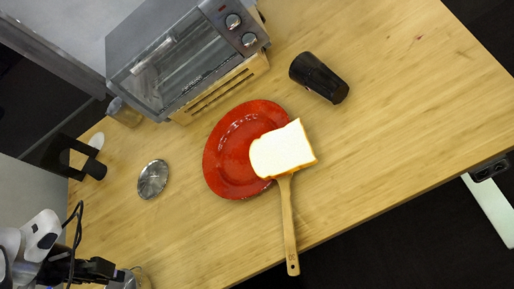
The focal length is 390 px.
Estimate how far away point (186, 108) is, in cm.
105.8
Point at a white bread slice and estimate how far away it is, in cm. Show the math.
Location: (272, 158)
Endpoints: (250, 163), (308, 140)
Span in pixels = sqrt((308 - 250)**2 + (163 - 140)**2) = 62 px
Actual span ~ 13.3 cm
Depth = focal length * actual span / span in pixels = 390 * 13.3 / 62 = 83.7 cm
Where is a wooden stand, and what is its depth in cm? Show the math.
Location: (217, 91)
Endpoints: (173, 120), (266, 57)
Span in pixels = sqrt((266 - 173)**2 + (120 - 57)**2) = 112 px
Actual span ~ 30.9 cm
Depth = focal length * actual span / span in pixels = 390 * 30.9 / 112 = 107.6 cm
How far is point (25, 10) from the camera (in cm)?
123.8
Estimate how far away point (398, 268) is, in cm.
140.1
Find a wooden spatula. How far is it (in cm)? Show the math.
Location: (284, 192)
Endpoints: (284, 176), (291, 276)
Span in pixels = sqrt((291 - 284)**2 + (276 - 176)**2) = 100 px
Actual span ~ 19.9 cm
Depth = focal length * actual span / span in pixels = 390 * 19.9 / 100 = 77.6 cm
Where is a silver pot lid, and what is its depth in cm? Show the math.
Location: (150, 182)
Endpoints: (143, 198), (162, 159)
Span in pixels = sqrt((162 - 143)**2 + (198 - 159)**2) = 43 px
Actual span ~ 11.9 cm
Depth = focal length * actual span / span in pixels = 390 * 11.9 / 43 = 107.9 cm
